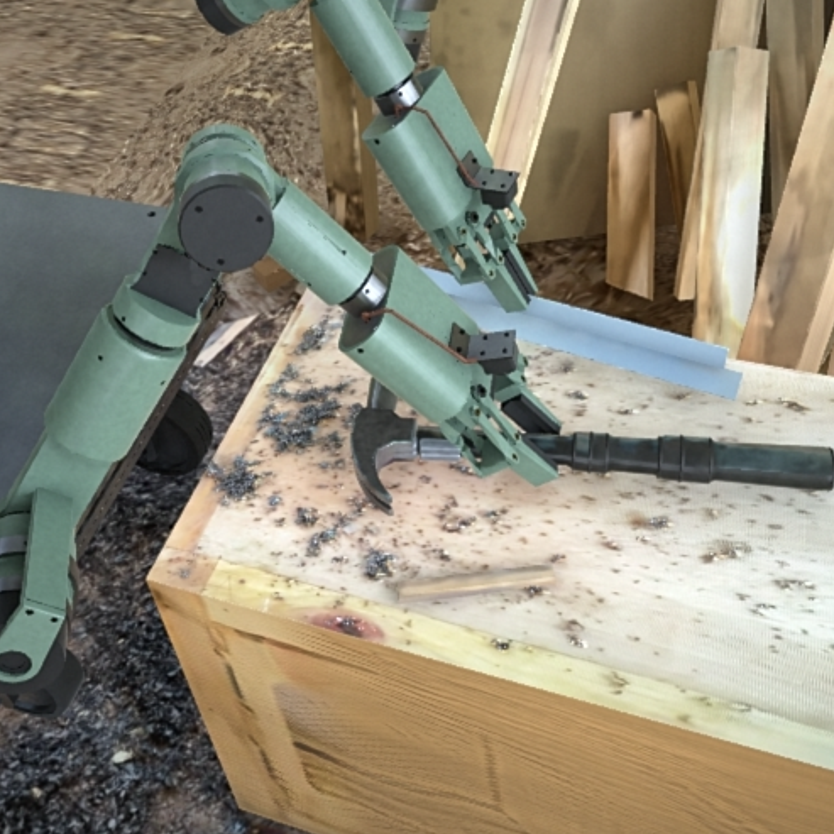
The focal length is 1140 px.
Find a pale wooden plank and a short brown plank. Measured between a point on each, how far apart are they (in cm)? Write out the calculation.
Pale wooden plank: pixel (735, 97), depth ≈ 139.9 cm
Short brown plank: pixel (626, 139), depth ≈ 160.5 cm
Offset in the image plane ≈ 8.2 cm
Depth offset = 160.5 - 139.9 = 20.6 cm
Total distance = √(offset in the image plane² + depth offset²) = √(8.2² + 20.6²) = 22.2 cm
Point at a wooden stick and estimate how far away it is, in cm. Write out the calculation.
Location: (467, 587)
Edges: (397, 593), (554, 574)
Size in the image = √((554 - 397)² + (593 - 574)²) = 158 px
Actual size ≈ 11.6 cm
Depth = focal length · actual size / size in the image = 1140 · 11.6 / 158 = 83.7 cm
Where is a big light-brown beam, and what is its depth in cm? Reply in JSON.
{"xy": [812, 281], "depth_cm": 112.5}
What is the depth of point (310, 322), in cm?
106.1
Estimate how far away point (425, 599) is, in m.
0.84
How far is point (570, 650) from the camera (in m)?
0.80
